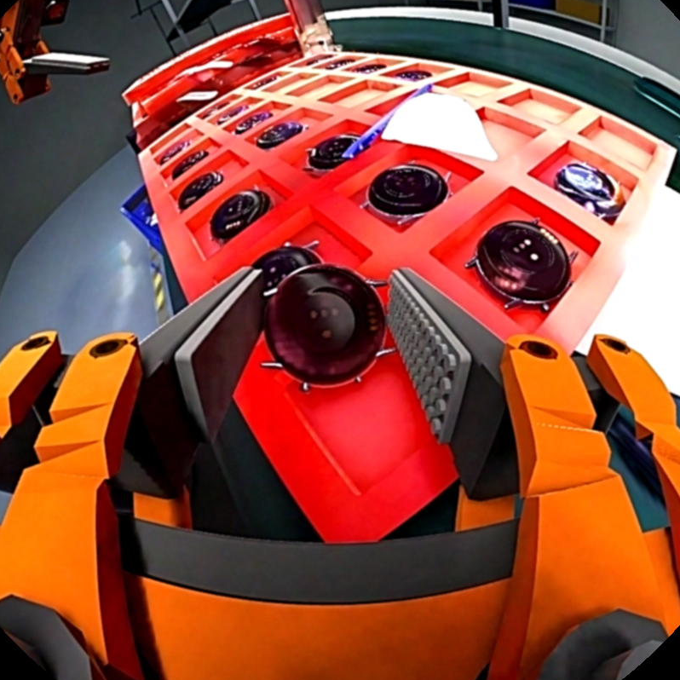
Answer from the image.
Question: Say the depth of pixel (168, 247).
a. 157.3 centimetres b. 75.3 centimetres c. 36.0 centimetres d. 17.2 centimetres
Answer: d. 17.2 centimetres

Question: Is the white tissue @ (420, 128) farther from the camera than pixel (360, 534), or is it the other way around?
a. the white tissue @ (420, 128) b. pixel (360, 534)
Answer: a. the white tissue @ (420, 128)

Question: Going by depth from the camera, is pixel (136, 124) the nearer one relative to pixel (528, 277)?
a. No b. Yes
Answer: a. No

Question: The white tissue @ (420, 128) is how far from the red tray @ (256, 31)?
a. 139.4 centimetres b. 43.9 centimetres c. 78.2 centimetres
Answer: b. 43.9 centimetres

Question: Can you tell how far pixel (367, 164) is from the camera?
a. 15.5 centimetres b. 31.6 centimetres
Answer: a. 15.5 centimetres

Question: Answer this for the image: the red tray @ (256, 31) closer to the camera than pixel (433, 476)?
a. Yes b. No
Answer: b. No

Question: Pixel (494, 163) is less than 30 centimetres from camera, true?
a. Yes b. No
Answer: a. Yes

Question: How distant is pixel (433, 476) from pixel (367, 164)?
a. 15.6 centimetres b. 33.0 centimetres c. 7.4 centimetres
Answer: a. 15.6 centimetres

